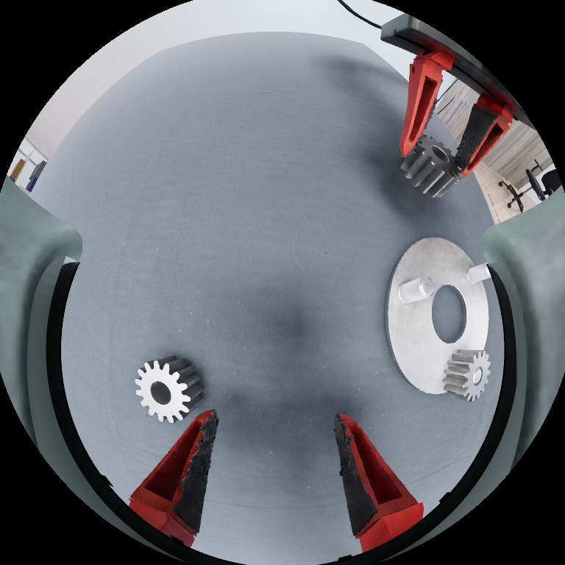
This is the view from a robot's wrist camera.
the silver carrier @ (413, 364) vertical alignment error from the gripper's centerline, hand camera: Up: 0.9 centimeters
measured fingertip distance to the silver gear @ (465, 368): 14.3 centimeters
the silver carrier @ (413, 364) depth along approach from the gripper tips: 3.5 centimeters
